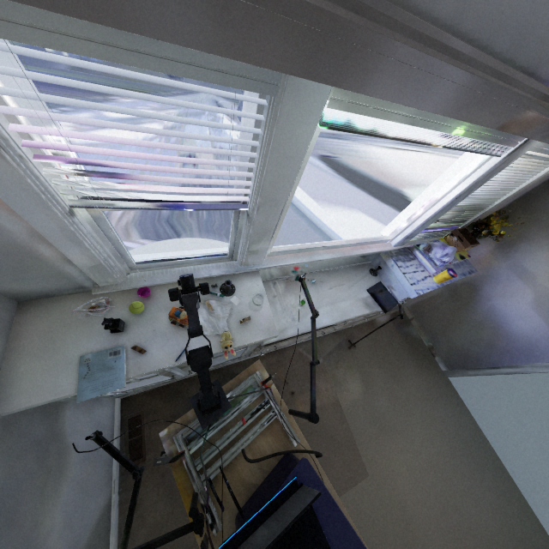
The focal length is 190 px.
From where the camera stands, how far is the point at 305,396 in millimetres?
1970

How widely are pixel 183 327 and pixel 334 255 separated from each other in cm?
111.9

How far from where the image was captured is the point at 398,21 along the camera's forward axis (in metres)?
0.441

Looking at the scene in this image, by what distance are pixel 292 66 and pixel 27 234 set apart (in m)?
0.940

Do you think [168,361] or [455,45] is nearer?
[455,45]

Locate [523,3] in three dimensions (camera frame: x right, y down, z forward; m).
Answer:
(0.675, -0.733, 0.524)

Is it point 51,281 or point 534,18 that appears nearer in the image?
point 534,18

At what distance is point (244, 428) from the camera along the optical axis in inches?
40.18

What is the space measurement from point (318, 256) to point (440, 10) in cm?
107.2

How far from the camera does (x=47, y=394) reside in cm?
76.6

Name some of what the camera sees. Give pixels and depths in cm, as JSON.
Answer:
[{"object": "light blue book", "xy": [98, 370], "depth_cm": 82.8}]

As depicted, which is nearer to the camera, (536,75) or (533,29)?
(533,29)

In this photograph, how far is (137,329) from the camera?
953 millimetres

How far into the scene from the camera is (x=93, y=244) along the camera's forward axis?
0.735 meters

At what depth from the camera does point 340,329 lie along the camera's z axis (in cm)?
244.4

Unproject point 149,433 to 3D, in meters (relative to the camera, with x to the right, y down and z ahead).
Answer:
(-1.002, 1.277, 1.553)

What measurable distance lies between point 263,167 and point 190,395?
6.387 feet

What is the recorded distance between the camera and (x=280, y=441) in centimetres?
106.1
